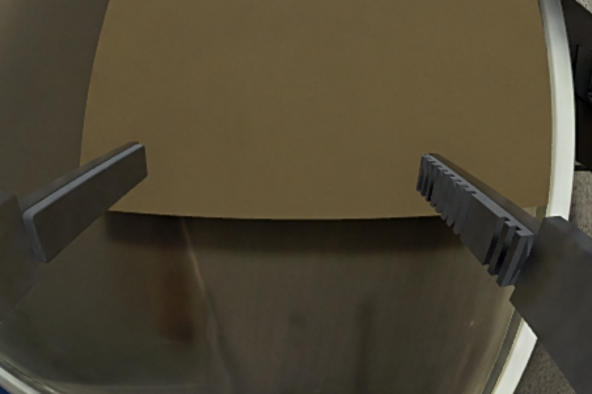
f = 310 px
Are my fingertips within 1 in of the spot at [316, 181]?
no
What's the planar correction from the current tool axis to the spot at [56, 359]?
8.4 in to the left, 7.9 in down
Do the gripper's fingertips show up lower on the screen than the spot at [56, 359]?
no
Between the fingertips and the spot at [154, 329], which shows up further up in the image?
the fingertips
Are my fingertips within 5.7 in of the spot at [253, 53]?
yes
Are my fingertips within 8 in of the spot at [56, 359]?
no
